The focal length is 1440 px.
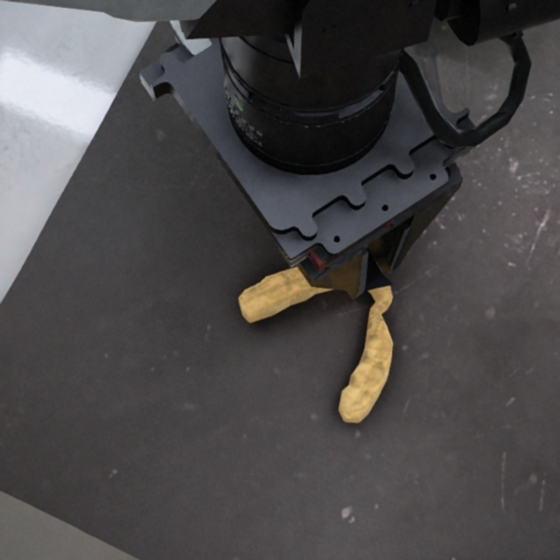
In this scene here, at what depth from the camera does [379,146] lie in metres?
0.491

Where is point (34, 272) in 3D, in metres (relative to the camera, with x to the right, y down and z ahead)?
(-0.103, -0.003, 0.602)

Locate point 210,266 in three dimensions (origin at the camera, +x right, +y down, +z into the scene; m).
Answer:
(-0.029, -0.006, 0.601)

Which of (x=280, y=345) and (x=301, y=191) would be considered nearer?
(x=301, y=191)

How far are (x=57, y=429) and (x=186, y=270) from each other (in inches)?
3.32

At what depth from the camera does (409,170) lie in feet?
1.603

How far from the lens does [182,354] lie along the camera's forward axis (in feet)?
1.942

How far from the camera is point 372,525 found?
57.4 cm

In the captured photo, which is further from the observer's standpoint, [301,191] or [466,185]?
[466,185]

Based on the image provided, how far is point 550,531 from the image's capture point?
1.876 ft

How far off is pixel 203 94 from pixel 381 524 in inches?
7.53

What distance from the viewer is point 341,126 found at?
44.8 centimetres

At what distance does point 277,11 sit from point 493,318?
27.6 centimetres

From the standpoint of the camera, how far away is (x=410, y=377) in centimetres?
58.8

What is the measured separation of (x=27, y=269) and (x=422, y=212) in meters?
0.180

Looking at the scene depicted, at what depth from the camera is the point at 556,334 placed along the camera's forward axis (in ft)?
1.940

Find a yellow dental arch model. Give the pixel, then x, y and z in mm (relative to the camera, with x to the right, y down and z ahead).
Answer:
(362, 395), at (33, 46, 576)
